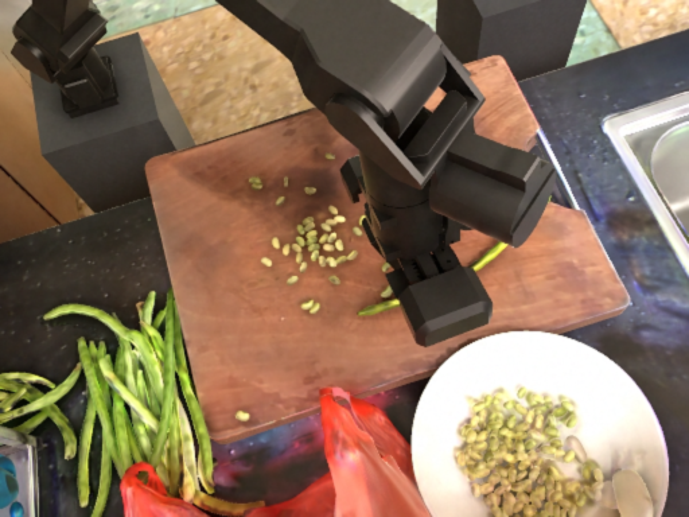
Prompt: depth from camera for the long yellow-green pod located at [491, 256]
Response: Around 620 millimeters

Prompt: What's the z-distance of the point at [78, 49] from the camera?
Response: Around 652 millimeters

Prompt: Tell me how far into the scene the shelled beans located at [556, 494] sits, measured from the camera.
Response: Around 551 millimeters

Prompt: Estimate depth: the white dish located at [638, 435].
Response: Around 556 millimeters

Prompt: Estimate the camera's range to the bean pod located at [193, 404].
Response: Around 599 millimeters

